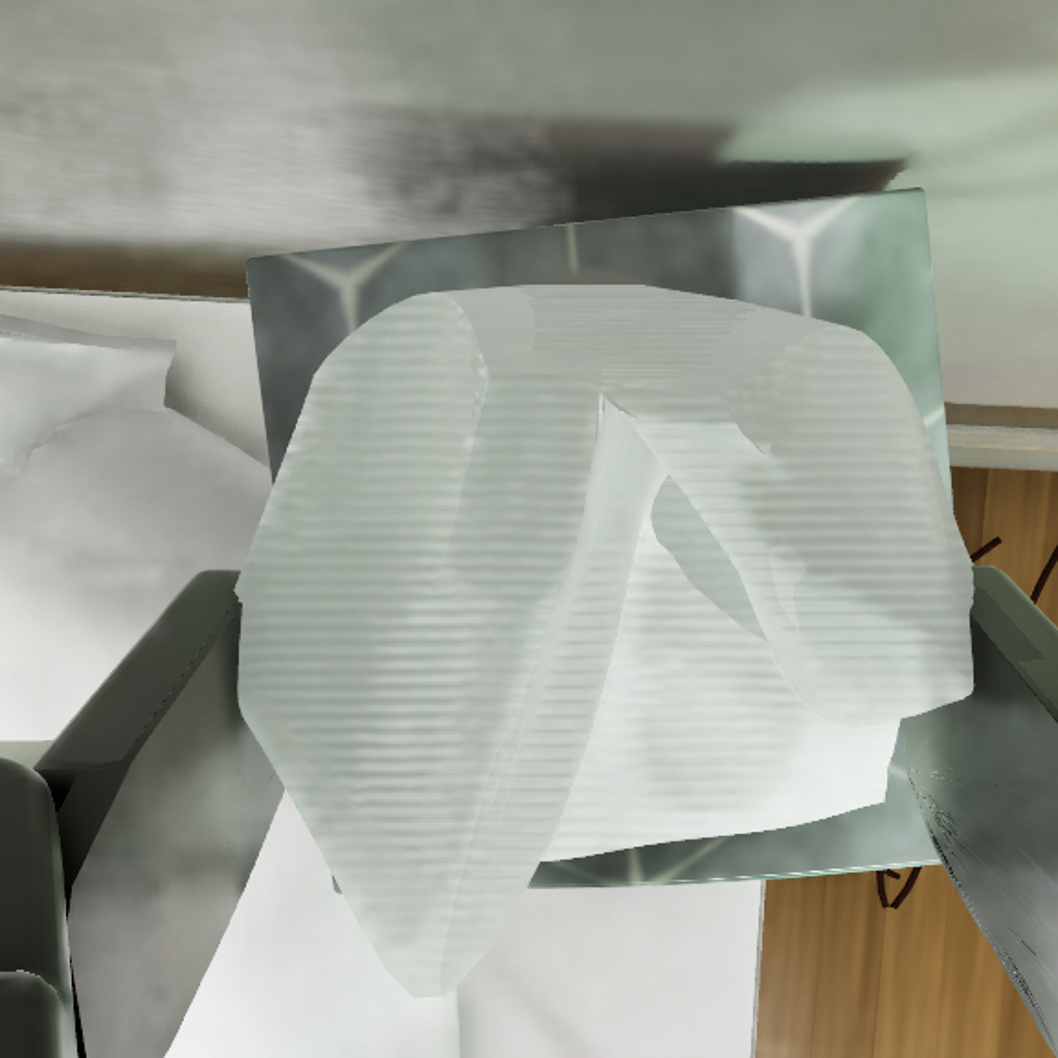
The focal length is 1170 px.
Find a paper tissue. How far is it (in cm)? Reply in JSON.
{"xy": [474, 649], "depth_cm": 7.2}
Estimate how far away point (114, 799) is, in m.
0.069
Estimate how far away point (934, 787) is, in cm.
10.0
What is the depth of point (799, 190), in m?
0.213
